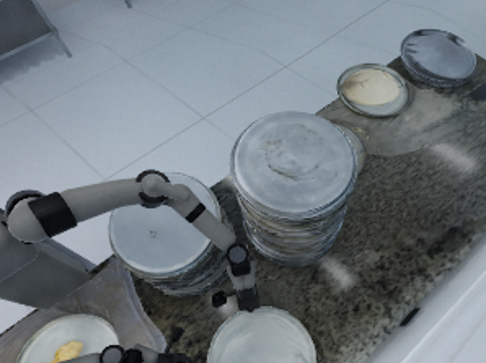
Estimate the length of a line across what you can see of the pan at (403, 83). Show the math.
True size ~ 34.5 cm
Edge pixels: (337, 90), (408, 90)
Size in the image = 408 - 337 = 71 px
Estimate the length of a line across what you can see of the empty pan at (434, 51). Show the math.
True size ~ 36.2 cm
Edge pixels: (401, 43), (474, 67)
Size in the image = sqrt((474 - 401)**2 + (67 - 43)**2) = 77 px
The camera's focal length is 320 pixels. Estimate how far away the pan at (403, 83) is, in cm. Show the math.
Distance from the camera = focal length * true size / size in the image = 320 * 34.5 / 71 = 155.5 cm
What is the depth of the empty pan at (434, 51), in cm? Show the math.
Distance from the camera = focal length * true size / size in the image = 320 * 36.2 / 77 = 150.4 cm
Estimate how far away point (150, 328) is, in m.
1.103
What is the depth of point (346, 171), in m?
0.880
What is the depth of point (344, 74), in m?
1.585
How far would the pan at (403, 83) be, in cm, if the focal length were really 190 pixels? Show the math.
Distance from the camera = focal length * true size / size in the image = 190 * 34.5 / 71 = 92.3 cm
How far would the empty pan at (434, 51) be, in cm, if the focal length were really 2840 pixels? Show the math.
Distance from the camera = focal length * true size / size in the image = 2840 * 36.2 / 77 = 1335.2 cm
